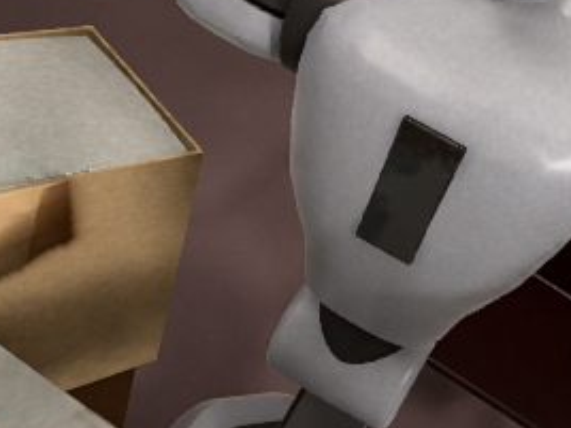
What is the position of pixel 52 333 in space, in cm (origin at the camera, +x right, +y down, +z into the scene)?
(-31.0, 16.2, 123.7)

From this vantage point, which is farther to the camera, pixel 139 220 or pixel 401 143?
pixel 139 220

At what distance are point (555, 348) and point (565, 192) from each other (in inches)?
41.81

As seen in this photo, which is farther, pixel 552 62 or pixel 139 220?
pixel 139 220

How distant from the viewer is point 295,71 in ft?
2.739

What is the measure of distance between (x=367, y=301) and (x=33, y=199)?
401mm

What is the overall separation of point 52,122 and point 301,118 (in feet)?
1.339

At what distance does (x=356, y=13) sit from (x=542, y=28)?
0.519 feet

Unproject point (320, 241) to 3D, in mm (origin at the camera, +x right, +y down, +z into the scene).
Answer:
(35, 27, 878)

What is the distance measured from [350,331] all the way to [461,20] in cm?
37.8

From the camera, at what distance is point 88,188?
1082 millimetres

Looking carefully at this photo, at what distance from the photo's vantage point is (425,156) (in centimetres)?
73.7

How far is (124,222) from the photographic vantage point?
3.804 ft

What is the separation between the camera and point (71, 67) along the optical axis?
47.30 inches

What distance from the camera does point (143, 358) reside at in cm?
140.7

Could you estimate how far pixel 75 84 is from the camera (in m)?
1.172

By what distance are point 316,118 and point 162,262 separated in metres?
0.533

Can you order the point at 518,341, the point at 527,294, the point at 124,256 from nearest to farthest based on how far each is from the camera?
the point at 124,256 → the point at 518,341 → the point at 527,294

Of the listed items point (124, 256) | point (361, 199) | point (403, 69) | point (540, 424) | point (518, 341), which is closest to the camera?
point (403, 69)

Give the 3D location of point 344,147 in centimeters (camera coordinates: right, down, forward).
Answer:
(5.2, -5.8, 78.0)

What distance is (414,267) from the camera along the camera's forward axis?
812 mm

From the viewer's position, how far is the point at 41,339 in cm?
123.4
